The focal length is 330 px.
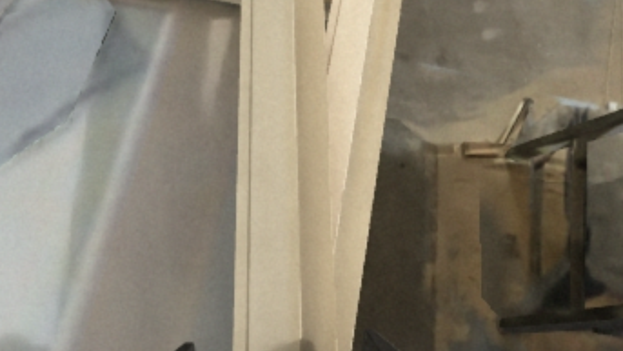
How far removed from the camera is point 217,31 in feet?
0.807

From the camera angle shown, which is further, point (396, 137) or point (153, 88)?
point (396, 137)

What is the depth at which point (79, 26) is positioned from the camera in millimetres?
236

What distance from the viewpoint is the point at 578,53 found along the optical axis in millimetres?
1339

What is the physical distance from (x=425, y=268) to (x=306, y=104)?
1012 millimetres

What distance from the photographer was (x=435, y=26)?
1332 mm

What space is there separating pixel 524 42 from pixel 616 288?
3.008ft

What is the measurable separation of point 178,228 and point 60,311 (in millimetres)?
77

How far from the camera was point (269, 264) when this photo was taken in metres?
0.109

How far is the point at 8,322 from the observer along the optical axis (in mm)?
172

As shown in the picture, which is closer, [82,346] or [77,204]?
[82,346]

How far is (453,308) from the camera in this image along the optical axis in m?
1.001

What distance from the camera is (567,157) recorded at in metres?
1.195

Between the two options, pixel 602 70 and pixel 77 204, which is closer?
pixel 77 204

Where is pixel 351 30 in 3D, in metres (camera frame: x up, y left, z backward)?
(0.074, -0.020, -0.181)

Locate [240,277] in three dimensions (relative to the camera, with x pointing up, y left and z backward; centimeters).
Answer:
(-3.4, 2.4, -10.7)

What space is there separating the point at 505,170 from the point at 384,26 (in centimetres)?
114.6
